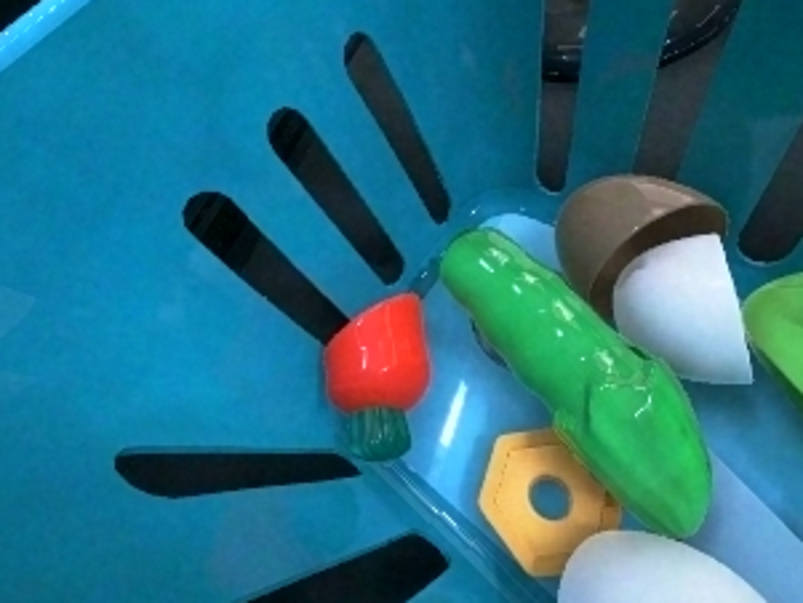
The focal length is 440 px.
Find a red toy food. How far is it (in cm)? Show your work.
Position in the image: (390, 345)
Opposite edges: (366, 309), (392, 458)
Size in the image = sqrt((392 - 366)**2 + (458 - 309)**2) = 151 px
Real size ~ 4.1 cm
Distance = focal length * real size / size in the image = 440 * 4.1 / 151 = 11.9 cm
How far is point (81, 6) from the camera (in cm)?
8.3
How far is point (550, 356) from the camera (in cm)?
10.5
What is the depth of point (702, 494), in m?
0.089
